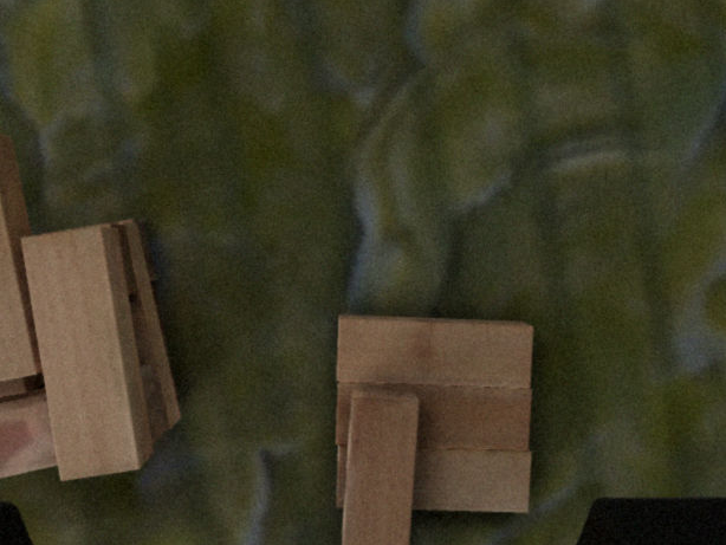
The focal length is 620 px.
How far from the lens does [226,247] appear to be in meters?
0.247

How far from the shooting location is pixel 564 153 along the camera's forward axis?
252mm

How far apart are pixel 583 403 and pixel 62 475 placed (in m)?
0.195

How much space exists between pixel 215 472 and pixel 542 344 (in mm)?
142

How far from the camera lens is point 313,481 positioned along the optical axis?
0.253m

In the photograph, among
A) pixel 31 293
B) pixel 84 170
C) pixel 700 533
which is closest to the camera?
pixel 700 533

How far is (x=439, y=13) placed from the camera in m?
0.247

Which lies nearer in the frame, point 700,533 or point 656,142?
point 700,533

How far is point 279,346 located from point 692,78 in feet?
0.654

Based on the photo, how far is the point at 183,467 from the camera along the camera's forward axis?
0.250 meters

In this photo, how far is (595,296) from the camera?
256mm

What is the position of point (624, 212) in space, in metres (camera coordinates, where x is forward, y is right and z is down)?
(0.255, 0.107, -0.025)

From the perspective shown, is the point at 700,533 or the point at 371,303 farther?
the point at 371,303

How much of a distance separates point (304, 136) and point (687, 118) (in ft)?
0.511

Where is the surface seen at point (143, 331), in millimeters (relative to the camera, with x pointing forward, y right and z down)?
(217, -77, 21)

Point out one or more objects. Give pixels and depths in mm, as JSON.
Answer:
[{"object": "wooden block", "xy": [97, 368], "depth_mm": 188}]

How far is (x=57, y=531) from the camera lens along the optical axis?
0.249 metres

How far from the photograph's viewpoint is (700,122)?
254mm
